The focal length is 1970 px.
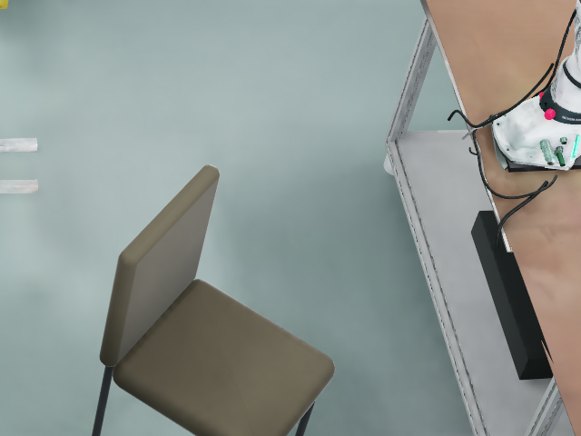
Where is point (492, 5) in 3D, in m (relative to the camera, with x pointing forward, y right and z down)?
(4.855, 0.499, -0.524)

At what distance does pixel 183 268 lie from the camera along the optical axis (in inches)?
172.77

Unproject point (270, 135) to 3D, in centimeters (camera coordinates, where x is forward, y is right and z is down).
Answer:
(544.3, -5.4, -22.7)

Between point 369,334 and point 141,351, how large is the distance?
88.5 cm

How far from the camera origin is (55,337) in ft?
15.957

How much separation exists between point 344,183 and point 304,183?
11.3 centimetres

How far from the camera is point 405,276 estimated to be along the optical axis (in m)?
5.202

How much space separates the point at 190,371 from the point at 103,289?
71.6 centimetres

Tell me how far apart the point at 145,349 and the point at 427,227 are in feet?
3.581

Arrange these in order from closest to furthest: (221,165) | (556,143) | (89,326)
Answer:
(556,143) → (89,326) → (221,165)

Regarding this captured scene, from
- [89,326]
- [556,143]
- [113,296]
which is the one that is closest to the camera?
[113,296]

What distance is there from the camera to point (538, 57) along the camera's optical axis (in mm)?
4764

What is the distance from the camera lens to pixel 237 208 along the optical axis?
5.247 meters

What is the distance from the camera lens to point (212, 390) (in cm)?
431.7

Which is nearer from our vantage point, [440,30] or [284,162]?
[440,30]

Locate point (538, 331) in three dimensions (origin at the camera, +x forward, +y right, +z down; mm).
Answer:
(4888, 618, 283)

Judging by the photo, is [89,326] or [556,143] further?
[89,326]

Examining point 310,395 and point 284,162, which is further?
point 284,162

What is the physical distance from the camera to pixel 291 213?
527.3cm

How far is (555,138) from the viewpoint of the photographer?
447.0 centimetres

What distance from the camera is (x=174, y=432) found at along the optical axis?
4746 mm

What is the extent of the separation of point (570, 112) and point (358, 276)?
3.141ft

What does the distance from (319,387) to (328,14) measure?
5.635ft
